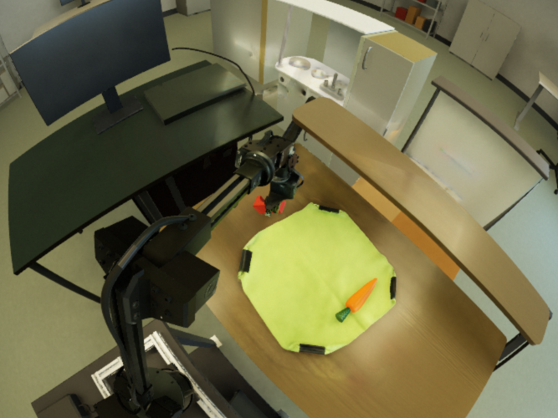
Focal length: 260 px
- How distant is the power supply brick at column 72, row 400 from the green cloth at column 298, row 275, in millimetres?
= 572
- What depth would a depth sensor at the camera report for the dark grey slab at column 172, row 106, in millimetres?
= 871
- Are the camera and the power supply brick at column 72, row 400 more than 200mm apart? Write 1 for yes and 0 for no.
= 1
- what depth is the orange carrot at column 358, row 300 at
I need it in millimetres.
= 473
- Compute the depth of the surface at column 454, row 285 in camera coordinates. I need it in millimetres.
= 516
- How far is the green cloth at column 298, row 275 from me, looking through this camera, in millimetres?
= 523
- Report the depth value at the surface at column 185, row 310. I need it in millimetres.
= 168
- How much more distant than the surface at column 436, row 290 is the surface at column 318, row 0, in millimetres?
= 611
